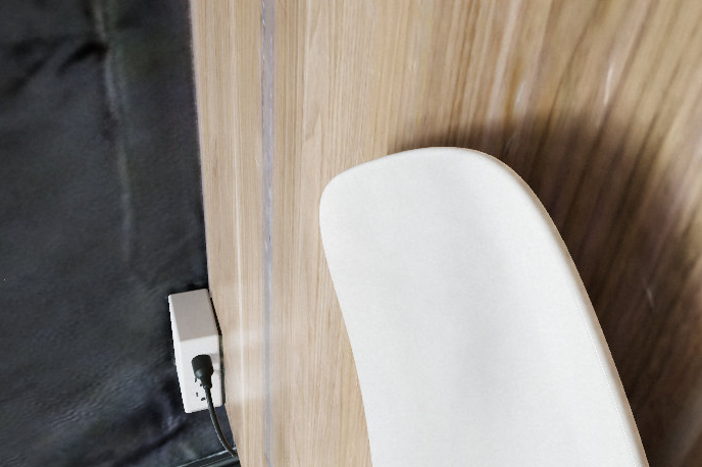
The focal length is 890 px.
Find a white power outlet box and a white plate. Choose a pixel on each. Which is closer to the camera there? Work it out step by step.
White power outlet box: at (193, 377), depth ≈ 101.5 cm
White plate: at (511, 398), depth ≈ 25.7 cm
Comparison: 25.7 < 101.5
Answer: white plate
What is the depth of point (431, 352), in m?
0.312
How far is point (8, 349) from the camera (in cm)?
94.3
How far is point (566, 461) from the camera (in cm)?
22.9
